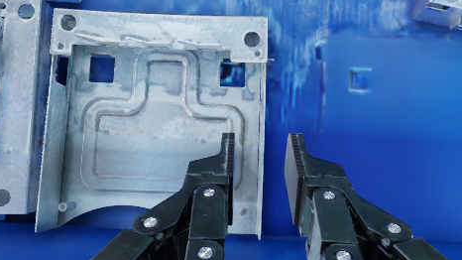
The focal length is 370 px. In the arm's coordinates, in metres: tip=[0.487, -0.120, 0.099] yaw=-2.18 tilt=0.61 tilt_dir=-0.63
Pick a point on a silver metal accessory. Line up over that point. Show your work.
Silver metal accessory: at (129, 156)
Spot straight below the gripper: (255, 158)
Gap right in the picture ≈ -0.069 m
Gap up in the picture ≈ -0.001 m
Picture right, in the arm's axes = (cos(yaw), sin(yaw)) = (cos(-2.18), sin(-2.18)) = (-0.572, -0.820)
Picture up, in the arm's axes = (-sin(yaw), cos(yaw)) = (0.820, -0.572)
Move = gap right × picture right + gap up × picture up = -0.069 × (-0.572, -0.820) + (-0.001) × (0.820, -0.572) = (0.039, 0.057) m
New position = tip + move = (0.487, -0.120) + (0.039, 0.057) = (0.526, -0.063) m
Distance to move = √(0.039² + 0.057²) = 0.069 m
Lined up already (within 0.02 m)? 0.069 ≥ 0.02, so no
